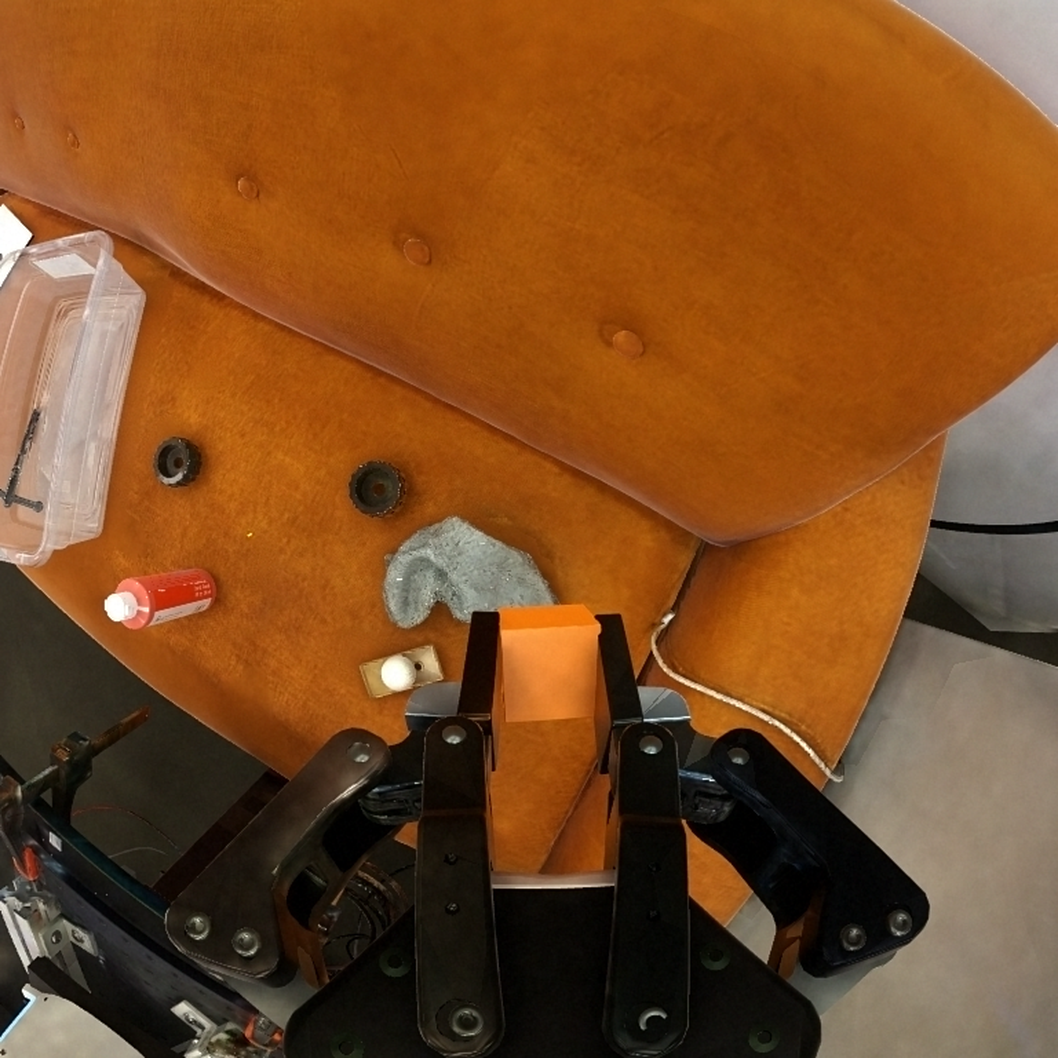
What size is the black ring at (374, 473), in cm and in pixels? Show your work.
Real size ~ 6.1 cm
Endpoints: (358, 509), (399, 468)
Size in pixels = sqrt((399 - 358)**2 + (509 - 468)**2) = 58 px
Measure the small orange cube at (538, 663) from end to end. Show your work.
Real size ~ 2.4 cm
Endpoints: (501, 665), (596, 660)
Size in pixels = sqrt((596 - 501)**2 + (665 - 660)**2) = 95 px
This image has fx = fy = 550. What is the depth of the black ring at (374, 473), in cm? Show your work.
Distance from the camera = focal length * real size / size in pixels = 550 * 6.1 / 58 = 57.8 cm
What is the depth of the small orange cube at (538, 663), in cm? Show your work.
Distance from the camera = focal length * real size / size in pixels = 550 * 2.4 / 95 = 13.9 cm
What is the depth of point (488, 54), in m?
0.23
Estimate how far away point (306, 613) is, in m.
0.58
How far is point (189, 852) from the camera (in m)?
0.43
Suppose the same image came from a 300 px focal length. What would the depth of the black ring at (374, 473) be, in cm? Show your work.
Distance from the camera = focal length * real size / size in pixels = 300 * 6.1 / 58 = 31.6 cm
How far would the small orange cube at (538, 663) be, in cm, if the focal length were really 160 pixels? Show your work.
Distance from the camera = focal length * real size / size in pixels = 160 * 2.4 / 95 = 4.0 cm
